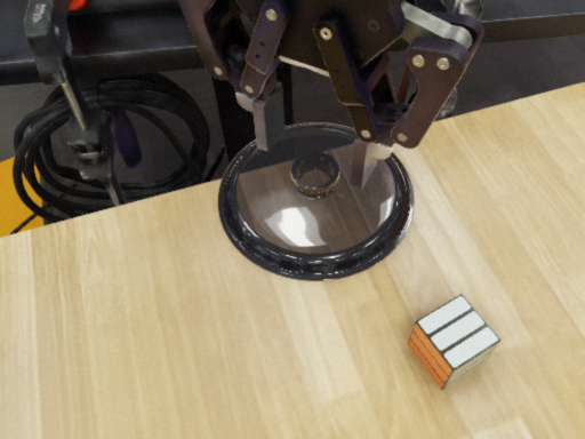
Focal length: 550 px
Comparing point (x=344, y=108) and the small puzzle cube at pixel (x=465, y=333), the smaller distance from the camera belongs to the small puzzle cube at pixel (x=465, y=333).
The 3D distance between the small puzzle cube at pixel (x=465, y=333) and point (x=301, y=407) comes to 9.0 cm.
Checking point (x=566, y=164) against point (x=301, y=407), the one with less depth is point (x=301, y=407).
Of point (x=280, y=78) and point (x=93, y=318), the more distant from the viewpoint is point (x=280, y=78).
